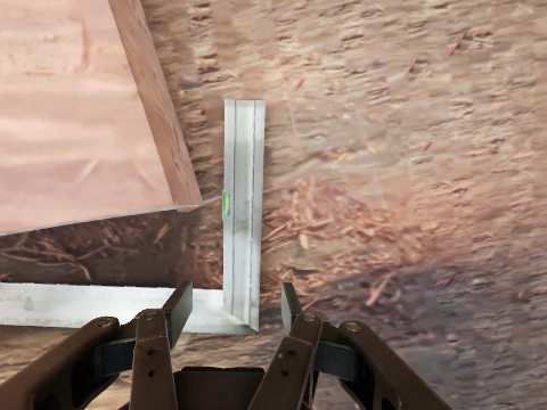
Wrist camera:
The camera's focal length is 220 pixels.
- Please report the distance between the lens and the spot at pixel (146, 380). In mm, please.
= 64
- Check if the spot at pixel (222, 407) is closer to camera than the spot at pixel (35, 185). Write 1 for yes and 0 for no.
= 1
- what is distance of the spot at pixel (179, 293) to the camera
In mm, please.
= 126
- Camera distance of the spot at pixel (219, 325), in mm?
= 217
